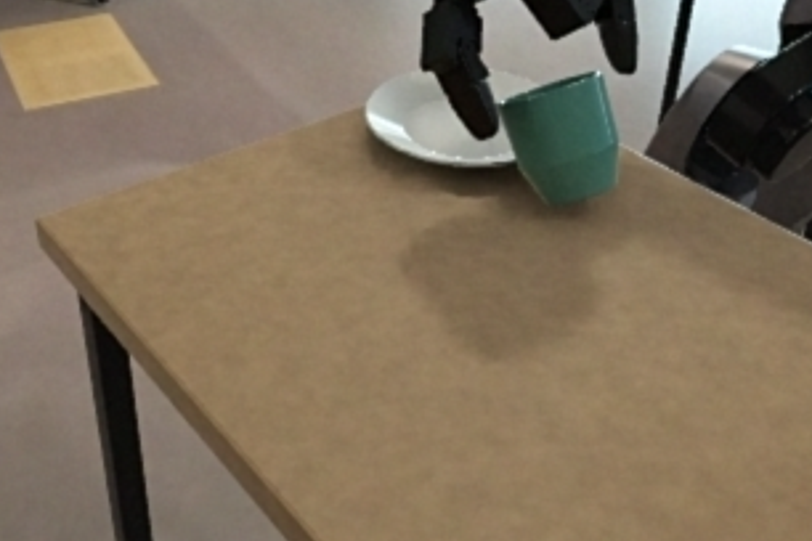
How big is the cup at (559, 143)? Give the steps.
Physical size ≈ 5.9 cm
Edges: (515, 158), (615, 125)
Apparent size = √((615 - 515)² + (158 - 125)²) = 105 px
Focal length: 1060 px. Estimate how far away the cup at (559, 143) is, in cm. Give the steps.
Distance = focal length · physical size / apparent size = 1060 · 5.9 / 105 = 59.6 cm
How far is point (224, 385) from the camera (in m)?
0.50
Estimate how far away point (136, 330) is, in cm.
53.7
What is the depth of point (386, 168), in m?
0.67
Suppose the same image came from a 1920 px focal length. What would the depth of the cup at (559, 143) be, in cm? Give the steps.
Distance = focal length · physical size / apparent size = 1920 · 5.9 / 105 = 107.9 cm
